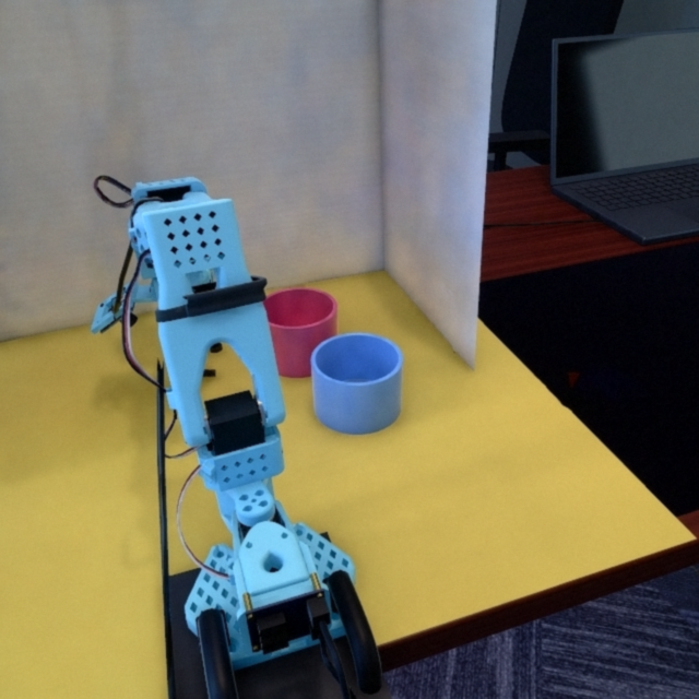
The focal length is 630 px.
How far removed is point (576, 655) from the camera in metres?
1.150

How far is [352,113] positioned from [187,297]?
1.379 feet

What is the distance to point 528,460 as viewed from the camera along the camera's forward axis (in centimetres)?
52.4

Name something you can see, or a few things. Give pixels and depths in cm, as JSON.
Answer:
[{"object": "round blue container", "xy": [364, 400], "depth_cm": 53.2}]

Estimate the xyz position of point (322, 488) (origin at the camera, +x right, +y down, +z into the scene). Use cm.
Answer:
(-2.1, 11.0, 50.2)

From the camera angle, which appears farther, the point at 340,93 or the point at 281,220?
the point at 281,220

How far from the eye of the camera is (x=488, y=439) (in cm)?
54.6

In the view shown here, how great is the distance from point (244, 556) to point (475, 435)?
0.257 metres

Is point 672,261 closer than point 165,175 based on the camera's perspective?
No

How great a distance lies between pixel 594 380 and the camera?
61.2 centimetres

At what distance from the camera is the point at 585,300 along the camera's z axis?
2.424 feet

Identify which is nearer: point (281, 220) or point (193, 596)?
point (193, 596)

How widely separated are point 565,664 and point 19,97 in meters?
1.190

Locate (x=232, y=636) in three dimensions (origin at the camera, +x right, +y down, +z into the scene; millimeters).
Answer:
(-70, 172, 380)

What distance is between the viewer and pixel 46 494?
1.653 feet

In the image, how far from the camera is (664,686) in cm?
110.1

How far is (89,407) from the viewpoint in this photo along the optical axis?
593 mm

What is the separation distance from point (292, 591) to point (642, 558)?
10.08 inches
